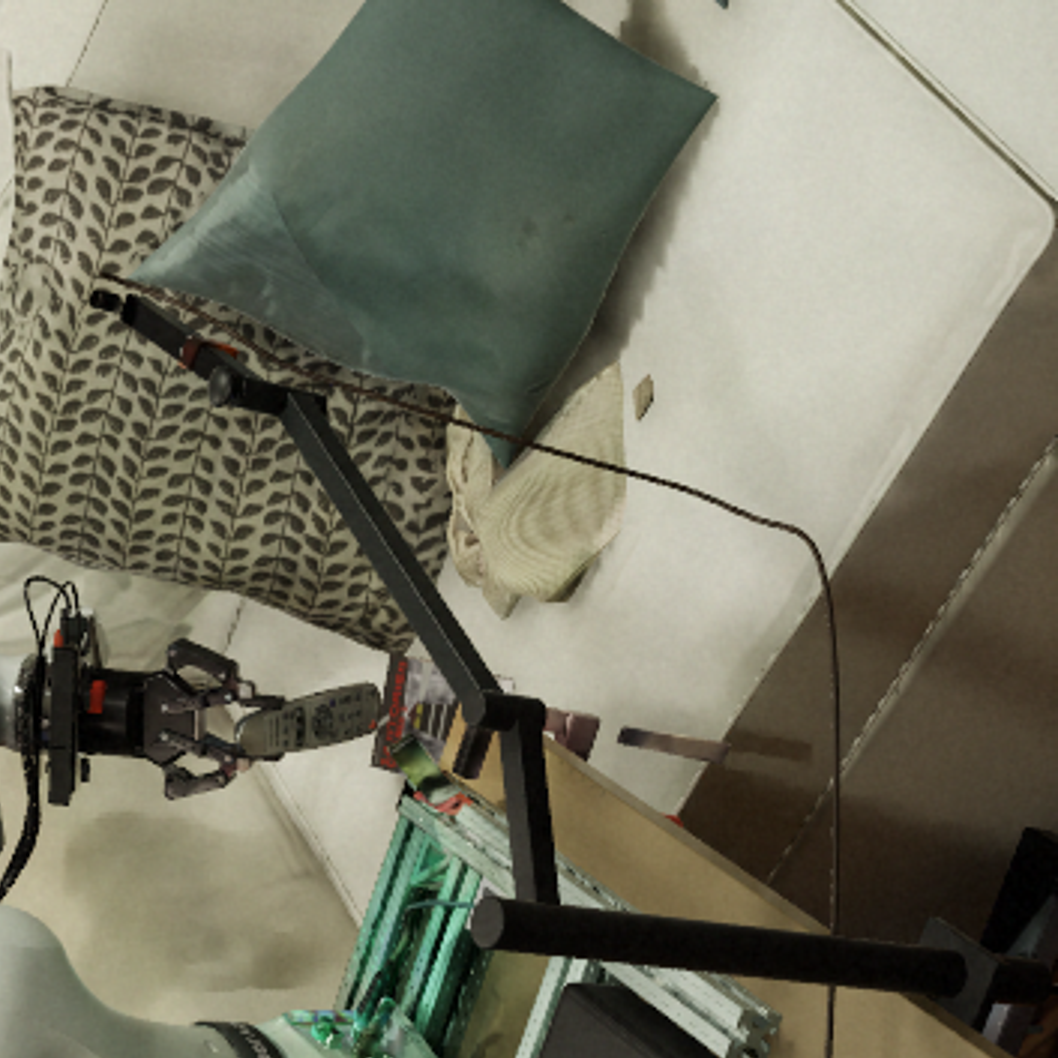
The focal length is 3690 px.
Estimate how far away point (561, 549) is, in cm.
305.7
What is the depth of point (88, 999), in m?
2.591
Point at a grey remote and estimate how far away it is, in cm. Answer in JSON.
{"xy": [331, 708], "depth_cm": 314.3}
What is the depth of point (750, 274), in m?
2.949
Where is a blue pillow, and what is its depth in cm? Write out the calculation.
Pixel: (412, 208)
Edges: (279, 102), (608, 286)
Apparent size = √((608 - 279)² + (286 - 102)²) = 377 px
Physical size ≈ 31.1 cm
Distance = focal length × physical size / apparent size = 3690 × 31.1 / 377 = 304.4 cm
